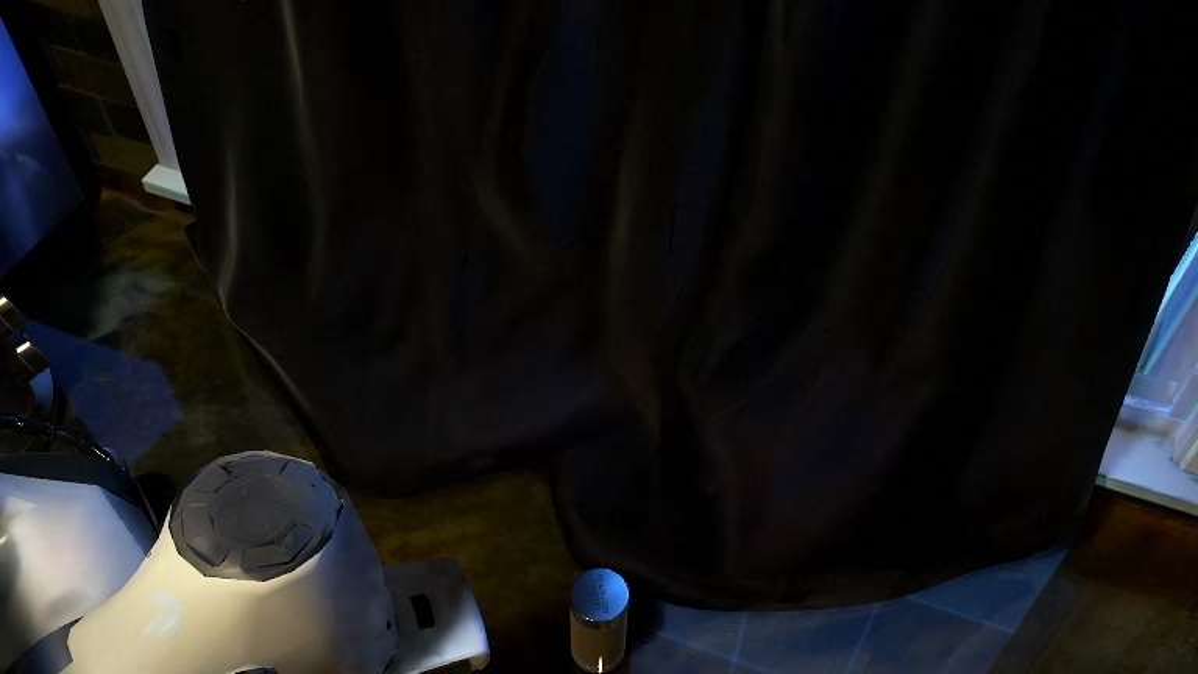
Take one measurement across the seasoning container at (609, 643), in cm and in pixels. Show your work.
Physical size ~ 4.1 cm
Opposite edges: (571, 641), (625, 643)
Size in the image = sqrt((625 - 571)**2 + (643 - 641)**2) = 54 px
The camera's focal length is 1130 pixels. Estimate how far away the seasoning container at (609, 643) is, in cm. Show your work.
Distance = focal length * physical size / size in the image = 1130 * 4.1 / 54 = 85.8 cm
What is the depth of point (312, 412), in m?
1.01
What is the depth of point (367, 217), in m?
0.98
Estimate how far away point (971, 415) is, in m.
0.89
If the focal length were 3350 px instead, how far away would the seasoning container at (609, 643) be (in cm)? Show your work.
Distance = focal length * physical size / size in the image = 3350 * 4.1 / 54 = 254.4 cm
